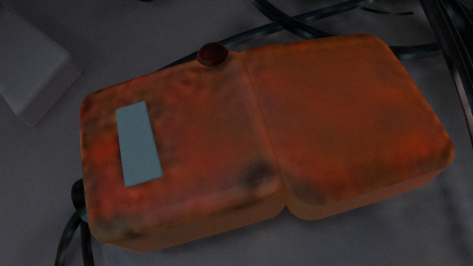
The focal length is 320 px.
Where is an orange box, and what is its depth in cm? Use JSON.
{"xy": [282, 132], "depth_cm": 13.0}
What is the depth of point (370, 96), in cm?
14.2
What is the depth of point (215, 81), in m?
0.140
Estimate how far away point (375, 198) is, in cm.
13.8
